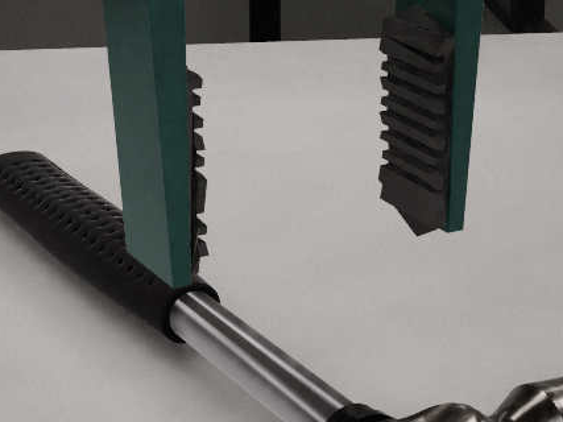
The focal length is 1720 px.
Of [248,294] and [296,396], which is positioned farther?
[248,294]

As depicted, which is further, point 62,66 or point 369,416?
point 62,66

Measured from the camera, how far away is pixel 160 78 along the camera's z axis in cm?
33.4

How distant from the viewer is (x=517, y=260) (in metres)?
0.495

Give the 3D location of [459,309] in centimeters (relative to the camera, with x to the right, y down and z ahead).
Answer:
(4.8, 2.6, 46.2)

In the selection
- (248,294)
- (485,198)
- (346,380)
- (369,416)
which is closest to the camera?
(369,416)

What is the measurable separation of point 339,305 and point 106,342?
0.065 metres

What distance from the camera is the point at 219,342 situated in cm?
40.4

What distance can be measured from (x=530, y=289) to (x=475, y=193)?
0.260 ft

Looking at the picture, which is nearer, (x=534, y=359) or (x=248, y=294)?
(x=534, y=359)

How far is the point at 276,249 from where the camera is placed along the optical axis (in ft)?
1.651

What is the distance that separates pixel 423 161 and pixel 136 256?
0.222 ft

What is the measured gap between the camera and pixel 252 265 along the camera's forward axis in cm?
49.2

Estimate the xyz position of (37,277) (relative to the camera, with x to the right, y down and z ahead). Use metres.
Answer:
(-0.069, 0.019, 0.484)

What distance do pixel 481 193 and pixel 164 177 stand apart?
0.738 feet

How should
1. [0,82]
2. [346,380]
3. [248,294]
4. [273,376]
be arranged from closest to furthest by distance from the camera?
[273,376]
[346,380]
[248,294]
[0,82]

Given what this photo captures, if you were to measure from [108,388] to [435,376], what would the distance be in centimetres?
8.0

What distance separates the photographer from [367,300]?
18.43 inches

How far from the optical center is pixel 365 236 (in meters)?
0.513

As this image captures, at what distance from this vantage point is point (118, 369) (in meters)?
0.428

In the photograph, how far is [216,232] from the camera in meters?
0.517

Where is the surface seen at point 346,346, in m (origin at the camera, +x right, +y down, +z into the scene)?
(0.017, 0.035, 0.440)

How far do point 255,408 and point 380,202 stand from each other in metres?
0.147
